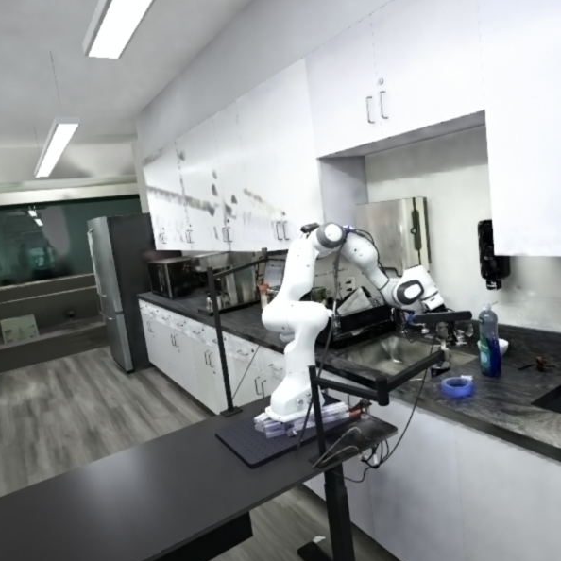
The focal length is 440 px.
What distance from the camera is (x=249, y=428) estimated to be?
163.5 centimetres

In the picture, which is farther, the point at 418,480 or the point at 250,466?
the point at 418,480

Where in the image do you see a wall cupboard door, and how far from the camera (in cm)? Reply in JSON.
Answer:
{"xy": [412, 64], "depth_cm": 164.1}

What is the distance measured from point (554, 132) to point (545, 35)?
0.28 metres

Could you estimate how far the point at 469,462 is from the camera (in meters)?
1.42

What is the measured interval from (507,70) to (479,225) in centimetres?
61.5

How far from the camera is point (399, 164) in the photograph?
2.21m

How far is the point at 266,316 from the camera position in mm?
1620

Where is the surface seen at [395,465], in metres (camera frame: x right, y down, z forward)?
(0.452, 0.722, 1.743)

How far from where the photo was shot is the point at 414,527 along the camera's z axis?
1.72 metres

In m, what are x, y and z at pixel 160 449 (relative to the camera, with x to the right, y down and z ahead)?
(-0.428, 0.601, 1.620)

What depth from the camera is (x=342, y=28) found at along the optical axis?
6.305 ft

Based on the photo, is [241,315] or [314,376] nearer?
[314,376]

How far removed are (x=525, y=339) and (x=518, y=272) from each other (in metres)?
0.28

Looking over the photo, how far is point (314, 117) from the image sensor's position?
2.19 meters

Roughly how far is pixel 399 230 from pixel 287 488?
4.036 feet

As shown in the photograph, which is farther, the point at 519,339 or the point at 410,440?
the point at 519,339

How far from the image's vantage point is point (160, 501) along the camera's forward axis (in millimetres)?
1314
